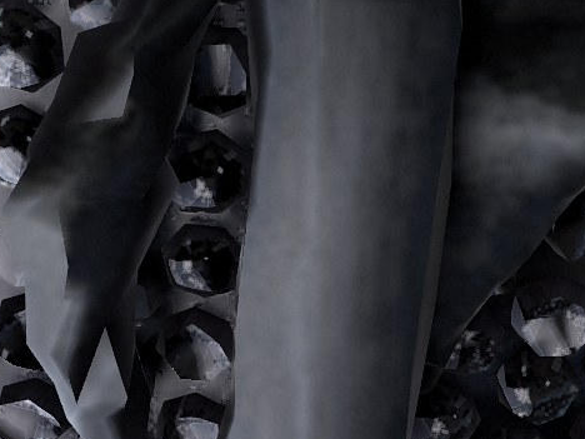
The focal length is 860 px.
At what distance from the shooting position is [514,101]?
0.077m

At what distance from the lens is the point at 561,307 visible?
9.9cm

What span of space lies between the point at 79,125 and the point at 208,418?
1.86 inches

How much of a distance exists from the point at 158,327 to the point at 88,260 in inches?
1.08

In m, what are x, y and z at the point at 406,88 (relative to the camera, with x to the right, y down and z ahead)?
(0.009, -0.010, 0.066)

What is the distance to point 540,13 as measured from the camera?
0.076m

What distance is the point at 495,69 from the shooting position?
0.077 metres

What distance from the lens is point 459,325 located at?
0.304ft

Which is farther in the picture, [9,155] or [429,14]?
[9,155]

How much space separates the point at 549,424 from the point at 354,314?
0.154ft

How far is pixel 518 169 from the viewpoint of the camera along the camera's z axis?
0.081 metres

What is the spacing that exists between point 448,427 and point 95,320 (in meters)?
0.047

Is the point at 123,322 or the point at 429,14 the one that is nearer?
the point at 429,14

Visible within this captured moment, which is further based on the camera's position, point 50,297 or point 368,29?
point 50,297

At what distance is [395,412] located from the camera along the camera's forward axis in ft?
0.276

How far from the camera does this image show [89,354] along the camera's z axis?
0.092 m

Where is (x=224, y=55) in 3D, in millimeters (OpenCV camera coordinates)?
(-7, -17, 89)

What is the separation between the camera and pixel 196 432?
11.3 cm

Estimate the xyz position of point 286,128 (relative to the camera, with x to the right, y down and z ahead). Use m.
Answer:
(0.000, -0.007, 0.069)

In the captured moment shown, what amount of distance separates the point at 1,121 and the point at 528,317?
0.207ft
